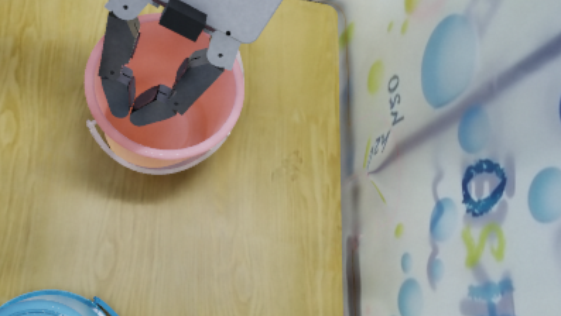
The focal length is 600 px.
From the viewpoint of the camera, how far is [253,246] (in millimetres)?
928

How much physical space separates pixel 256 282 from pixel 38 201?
0.344 m

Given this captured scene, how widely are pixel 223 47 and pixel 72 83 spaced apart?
408mm

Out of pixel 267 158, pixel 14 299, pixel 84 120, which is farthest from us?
pixel 267 158

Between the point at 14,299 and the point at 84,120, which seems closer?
the point at 14,299

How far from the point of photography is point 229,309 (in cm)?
88.9

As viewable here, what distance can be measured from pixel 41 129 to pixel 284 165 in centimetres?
38.5

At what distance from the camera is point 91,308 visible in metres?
0.830

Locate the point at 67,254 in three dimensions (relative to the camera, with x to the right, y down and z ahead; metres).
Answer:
(-0.307, 0.138, 0.846)

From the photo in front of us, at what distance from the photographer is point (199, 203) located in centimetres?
92.4

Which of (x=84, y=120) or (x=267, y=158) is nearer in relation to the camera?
(x=84, y=120)

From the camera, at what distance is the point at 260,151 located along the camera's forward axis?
97.8cm

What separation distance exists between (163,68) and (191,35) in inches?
13.95

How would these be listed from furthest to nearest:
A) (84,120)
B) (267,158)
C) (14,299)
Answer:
(267,158) > (84,120) > (14,299)

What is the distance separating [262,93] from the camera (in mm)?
1010

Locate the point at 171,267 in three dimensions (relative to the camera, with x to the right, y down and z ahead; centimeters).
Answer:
(-16.3, 16.1, 88.3)

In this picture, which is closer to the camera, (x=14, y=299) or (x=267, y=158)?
(x=14, y=299)

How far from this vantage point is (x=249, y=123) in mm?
987

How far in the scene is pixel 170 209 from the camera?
908mm

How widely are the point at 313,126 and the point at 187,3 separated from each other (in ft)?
1.547

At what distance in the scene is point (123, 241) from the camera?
2.867ft

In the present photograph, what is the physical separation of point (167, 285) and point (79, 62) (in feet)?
1.240

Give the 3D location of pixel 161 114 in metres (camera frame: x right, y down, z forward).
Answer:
(-0.136, -0.049, 0.670)
